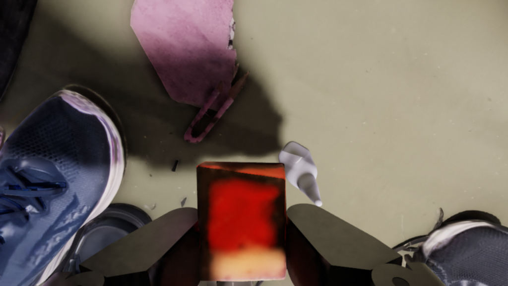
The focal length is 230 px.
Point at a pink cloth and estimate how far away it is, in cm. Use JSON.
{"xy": [192, 50], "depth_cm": 22.7}
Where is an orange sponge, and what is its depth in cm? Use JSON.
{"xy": [229, 215], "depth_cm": 11.3}
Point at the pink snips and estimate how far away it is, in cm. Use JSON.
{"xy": [233, 90], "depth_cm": 24.1}
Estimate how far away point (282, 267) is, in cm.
11.9
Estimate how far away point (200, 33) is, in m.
0.21
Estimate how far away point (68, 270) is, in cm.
24.8
